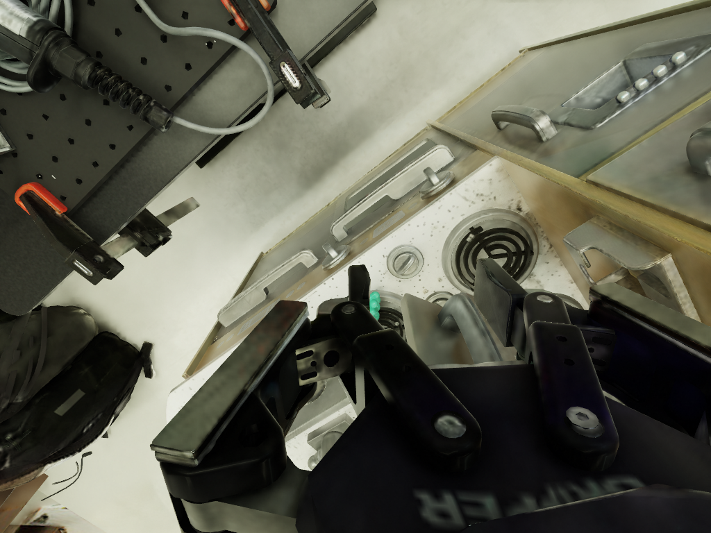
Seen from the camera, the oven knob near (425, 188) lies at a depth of 21.3 inches.
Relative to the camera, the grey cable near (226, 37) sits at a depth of 10.2 inches.
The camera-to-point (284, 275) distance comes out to 30.6 inches.
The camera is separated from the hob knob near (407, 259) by 20.7 inches.
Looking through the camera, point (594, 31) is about 24.6 inches away.
